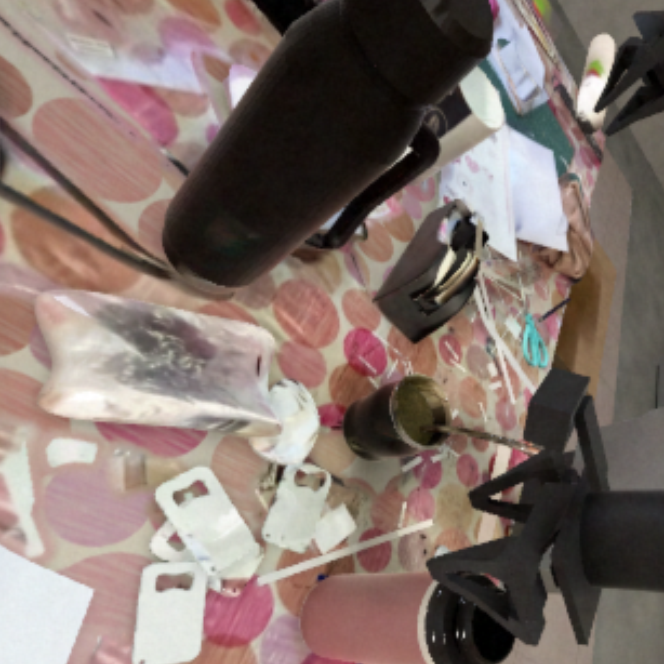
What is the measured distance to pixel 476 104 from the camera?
694 mm

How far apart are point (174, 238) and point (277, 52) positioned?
0.19 m

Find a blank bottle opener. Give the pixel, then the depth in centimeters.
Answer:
[204,530], 43.1 centimeters

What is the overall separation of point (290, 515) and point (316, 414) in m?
0.10

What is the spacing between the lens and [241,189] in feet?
1.33

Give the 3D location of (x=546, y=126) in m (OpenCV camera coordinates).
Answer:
(0.478, -0.432, 1.091)

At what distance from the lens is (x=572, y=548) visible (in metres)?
0.22

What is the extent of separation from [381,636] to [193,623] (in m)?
0.15

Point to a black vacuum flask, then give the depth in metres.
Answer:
[301, 161], 0.361 metres

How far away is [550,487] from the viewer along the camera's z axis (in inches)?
10.52

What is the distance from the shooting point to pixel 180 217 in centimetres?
47.3

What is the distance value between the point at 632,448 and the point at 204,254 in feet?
1.99

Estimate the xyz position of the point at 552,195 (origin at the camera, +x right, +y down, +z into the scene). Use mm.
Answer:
(420, -246, 913)

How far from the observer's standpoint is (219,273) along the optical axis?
488 millimetres

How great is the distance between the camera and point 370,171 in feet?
1.19

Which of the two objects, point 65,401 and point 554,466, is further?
point 65,401

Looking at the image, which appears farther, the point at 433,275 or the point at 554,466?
the point at 433,275

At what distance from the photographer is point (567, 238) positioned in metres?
0.89
